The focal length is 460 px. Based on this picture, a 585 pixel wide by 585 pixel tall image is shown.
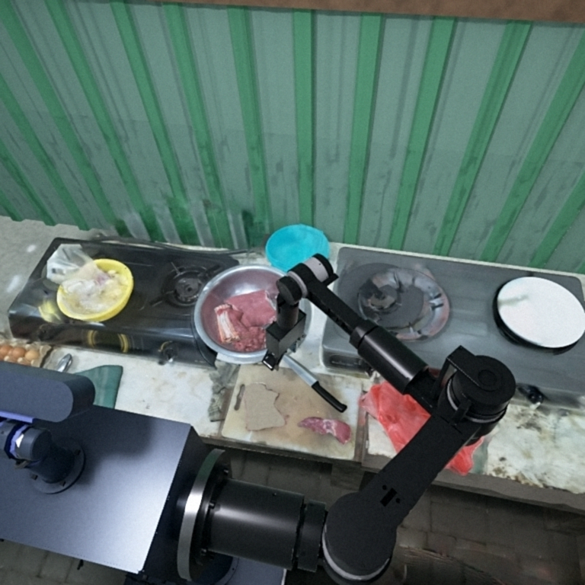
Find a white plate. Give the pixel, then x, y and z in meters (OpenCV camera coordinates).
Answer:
(541, 325), at (0.646, 0.086, 1.179)

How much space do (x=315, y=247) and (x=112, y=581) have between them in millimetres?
1400

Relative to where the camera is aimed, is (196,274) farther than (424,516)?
No

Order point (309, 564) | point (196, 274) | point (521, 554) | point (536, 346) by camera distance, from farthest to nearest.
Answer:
1. point (521, 554)
2. point (196, 274)
3. point (536, 346)
4. point (309, 564)

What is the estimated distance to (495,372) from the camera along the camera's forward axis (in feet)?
1.981

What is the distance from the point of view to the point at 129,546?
537 millimetres

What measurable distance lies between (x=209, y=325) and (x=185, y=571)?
82.1 cm

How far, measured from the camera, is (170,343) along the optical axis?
54.38 inches

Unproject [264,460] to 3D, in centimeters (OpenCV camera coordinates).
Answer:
(-11.4, 69.0, 186.8)

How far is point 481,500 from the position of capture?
5.740ft

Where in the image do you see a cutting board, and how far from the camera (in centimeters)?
(271, 420), 119.3 centimeters

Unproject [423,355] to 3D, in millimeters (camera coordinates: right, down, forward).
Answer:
(338, 161, 1169)

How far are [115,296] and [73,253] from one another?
187 mm

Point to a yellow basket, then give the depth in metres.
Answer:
(119, 268), 1.422 metres

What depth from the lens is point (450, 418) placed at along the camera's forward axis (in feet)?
2.038

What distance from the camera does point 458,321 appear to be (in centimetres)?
122.4

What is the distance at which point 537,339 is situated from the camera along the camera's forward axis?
45.12 inches

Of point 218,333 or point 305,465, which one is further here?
point 305,465

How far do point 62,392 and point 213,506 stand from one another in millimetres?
250

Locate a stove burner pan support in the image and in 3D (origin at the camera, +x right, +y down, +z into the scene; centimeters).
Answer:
(399, 279), at (30.5, -3.8, 129.9)

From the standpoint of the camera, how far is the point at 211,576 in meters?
1.270
